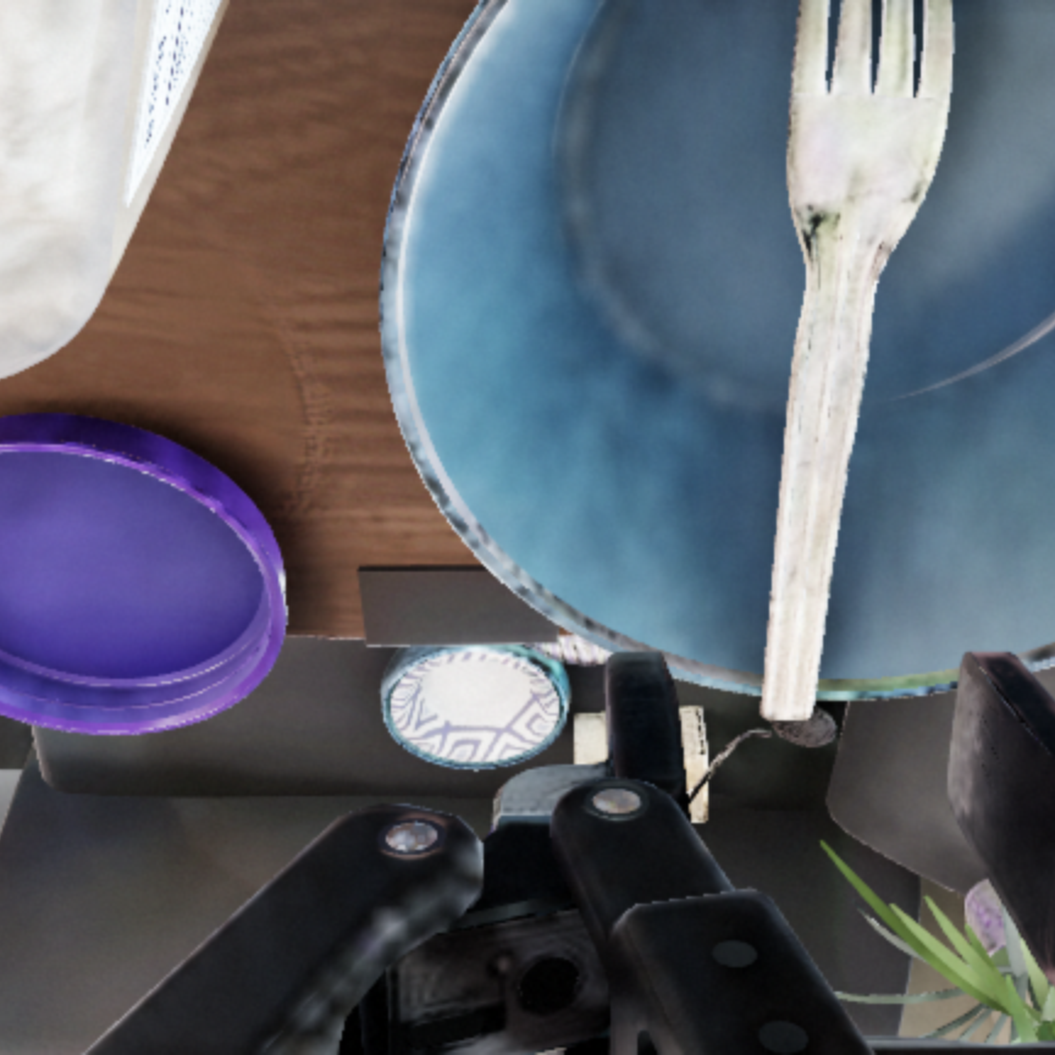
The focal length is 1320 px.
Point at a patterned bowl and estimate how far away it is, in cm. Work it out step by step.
Position in the image: (496, 699)
Opposite edges: (391, 706), (558, 706)
Size in the image = 558 - 391 = 167 px
Real size: about 16.5 cm
Depth = focal length * real size / size in the image = 1320 * 16.5 / 167 = 130.4 cm
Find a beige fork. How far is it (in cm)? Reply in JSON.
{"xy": [841, 157], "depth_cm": 22.0}
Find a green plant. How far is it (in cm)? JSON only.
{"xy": [990, 982], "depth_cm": 113.9}
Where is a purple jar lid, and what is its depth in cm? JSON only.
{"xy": [113, 594], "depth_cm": 32.3}
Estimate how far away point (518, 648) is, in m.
1.270
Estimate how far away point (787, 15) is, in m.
0.234
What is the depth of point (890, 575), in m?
0.276
